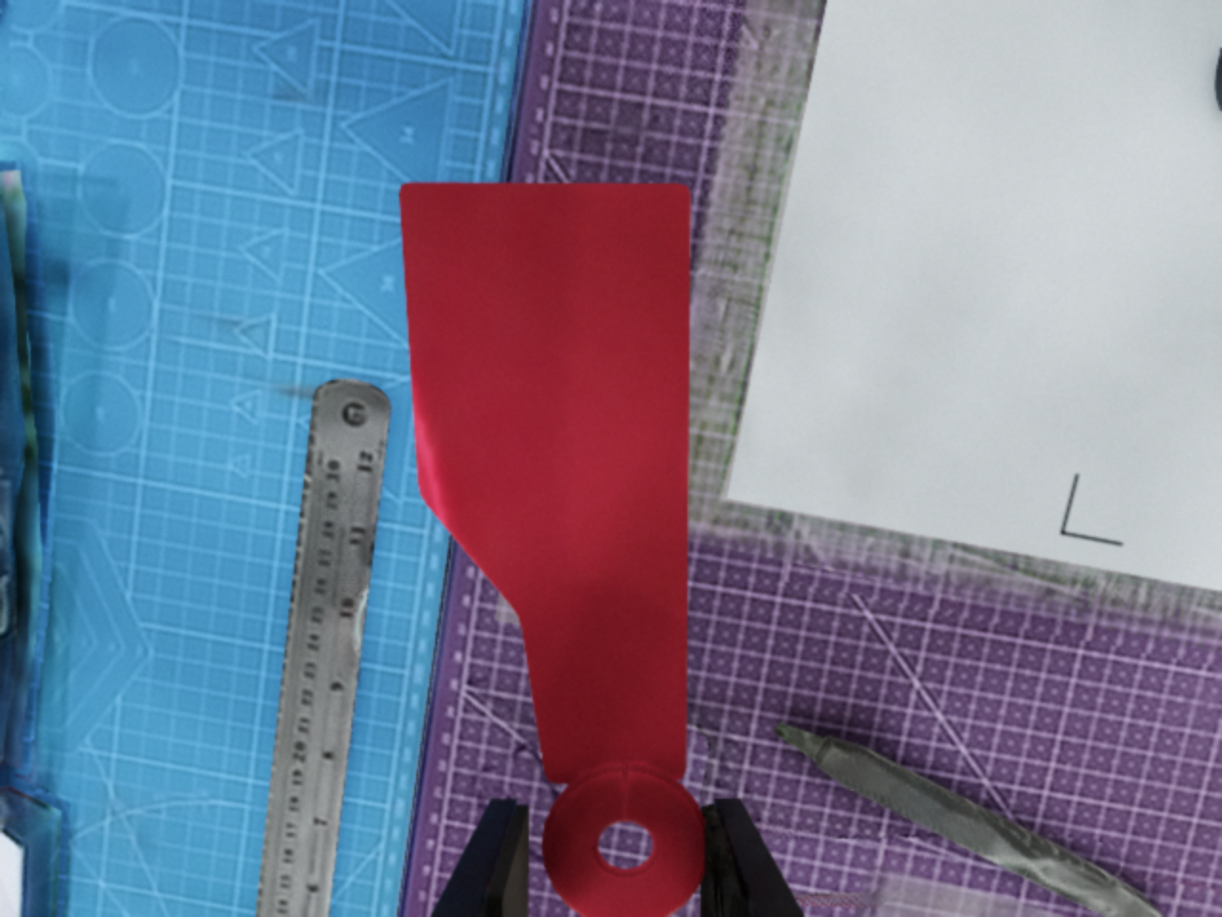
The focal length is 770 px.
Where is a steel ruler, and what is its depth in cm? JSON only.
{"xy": [325, 640], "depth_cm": 26.4}
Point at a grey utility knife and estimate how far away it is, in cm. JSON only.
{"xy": [1022, 853], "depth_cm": 25.3}
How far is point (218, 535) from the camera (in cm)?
26.3
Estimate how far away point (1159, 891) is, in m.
0.262
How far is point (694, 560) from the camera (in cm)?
25.7
